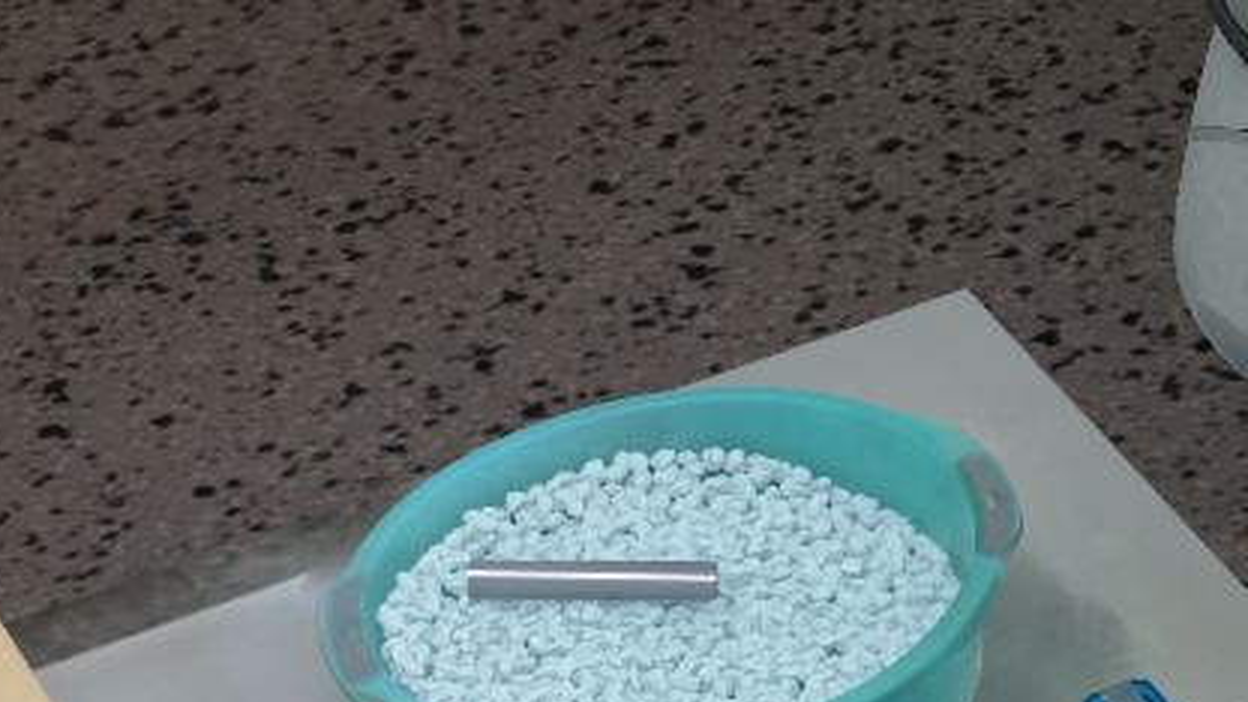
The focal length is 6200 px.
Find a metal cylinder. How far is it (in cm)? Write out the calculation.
Location: (574, 574)
Endpoints: (468, 580), (719, 580)
Span in the image = 719 - 468 = 251 px
Actual span: about 11.9 cm
Depth = focal length * actual span / span in the image = 6200 * 11.9 / 251 = 293.9 cm
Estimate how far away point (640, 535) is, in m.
2.990
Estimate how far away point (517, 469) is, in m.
3.029
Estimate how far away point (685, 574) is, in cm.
292.9
